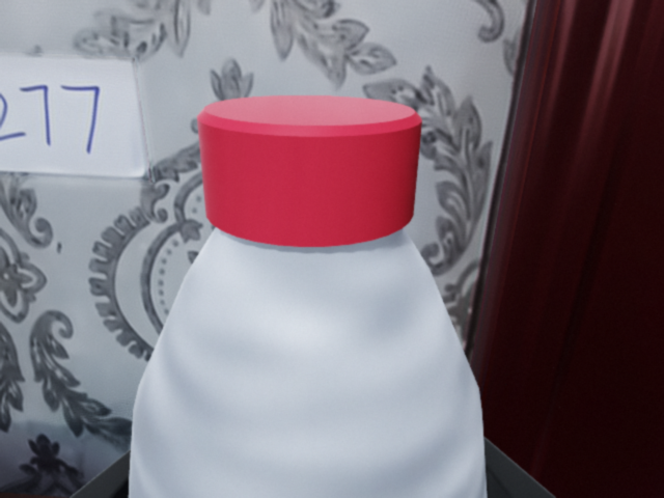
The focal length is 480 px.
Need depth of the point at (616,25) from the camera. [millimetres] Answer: 257 mm
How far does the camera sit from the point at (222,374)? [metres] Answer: 0.060 m
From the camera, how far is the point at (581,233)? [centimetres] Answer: 30.0 cm
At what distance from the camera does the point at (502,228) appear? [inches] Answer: 12.7 in
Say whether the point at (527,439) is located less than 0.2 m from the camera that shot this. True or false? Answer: false
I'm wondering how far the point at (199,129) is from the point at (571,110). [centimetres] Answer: 27.3 cm
